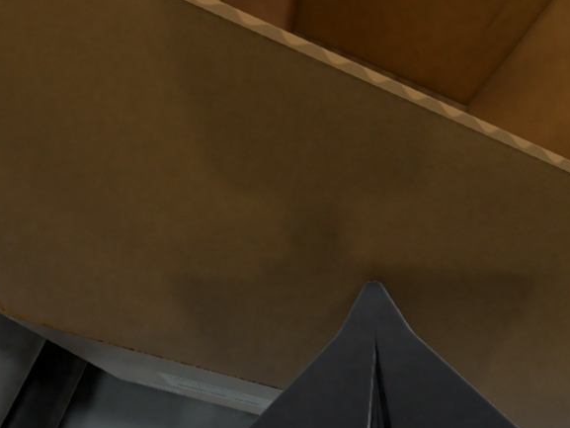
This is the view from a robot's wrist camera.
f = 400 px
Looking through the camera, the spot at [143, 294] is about 15.0 centimeters away.
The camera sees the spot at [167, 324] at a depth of 16.6 centimeters.
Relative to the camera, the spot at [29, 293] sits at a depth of 17.3 centimeters.
